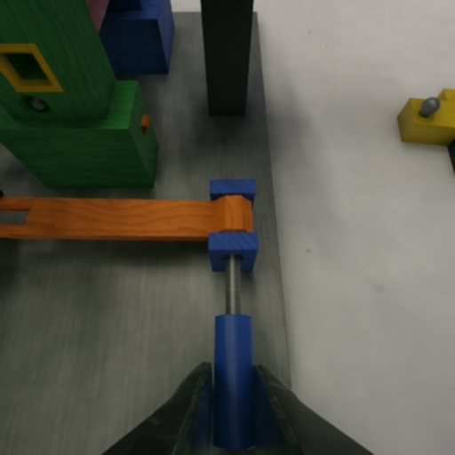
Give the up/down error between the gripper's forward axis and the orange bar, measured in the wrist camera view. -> 1.3 inches up.
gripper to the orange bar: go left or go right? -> Left.
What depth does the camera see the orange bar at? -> 4.7 inches.
